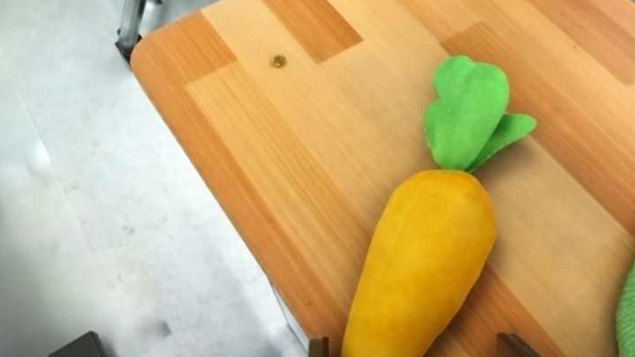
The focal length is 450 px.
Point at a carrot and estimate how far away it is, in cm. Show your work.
Position in the image: (425, 291)
Endpoints: (375, 228), (481, 268)
Size in pixels = √((481 - 375)² + (268 - 228)²) = 113 px
True size ≈ 4.0 cm
Distance from the camera = focal length × true size / size in pixels = 450 × 4.0 / 113 = 15.9 cm
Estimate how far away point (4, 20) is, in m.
0.981
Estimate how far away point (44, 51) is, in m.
0.951
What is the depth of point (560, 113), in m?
0.215
